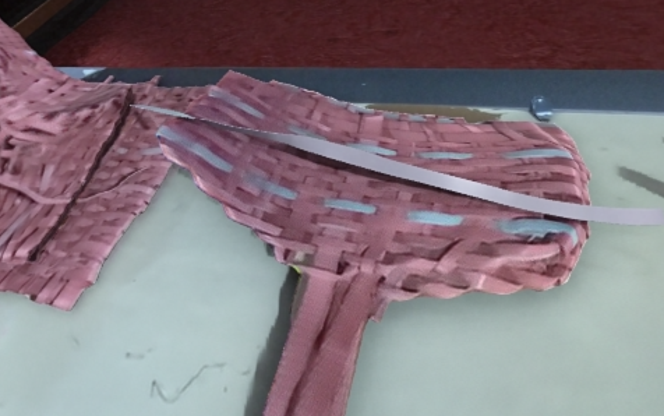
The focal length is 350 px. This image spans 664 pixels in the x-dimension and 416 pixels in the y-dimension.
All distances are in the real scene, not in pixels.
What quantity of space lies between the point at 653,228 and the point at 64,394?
0.919ft

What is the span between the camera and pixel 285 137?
0.165 metres

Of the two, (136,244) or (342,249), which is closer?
(342,249)

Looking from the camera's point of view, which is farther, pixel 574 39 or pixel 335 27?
pixel 335 27

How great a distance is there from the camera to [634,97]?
0.220 metres

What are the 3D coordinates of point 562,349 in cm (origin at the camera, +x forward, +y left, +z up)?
(14.5, -9.0, -5.6)

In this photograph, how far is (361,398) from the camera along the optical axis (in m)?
0.140

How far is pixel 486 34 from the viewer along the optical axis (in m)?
1.219

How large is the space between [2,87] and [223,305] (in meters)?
0.238

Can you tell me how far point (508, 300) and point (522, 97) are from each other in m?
0.139

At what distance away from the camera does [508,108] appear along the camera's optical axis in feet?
0.742

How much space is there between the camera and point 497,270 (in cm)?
14.6

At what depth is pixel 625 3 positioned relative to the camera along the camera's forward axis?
1231 millimetres

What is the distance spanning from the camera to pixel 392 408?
13.8 centimetres

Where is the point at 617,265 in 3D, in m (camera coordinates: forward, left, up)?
(0.163, -0.123, -0.025)

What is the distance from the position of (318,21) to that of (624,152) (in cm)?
142.7

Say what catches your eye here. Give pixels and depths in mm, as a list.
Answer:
- grey strip (441, 177): 155 mm

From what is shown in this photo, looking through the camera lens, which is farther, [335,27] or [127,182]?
[335,27]
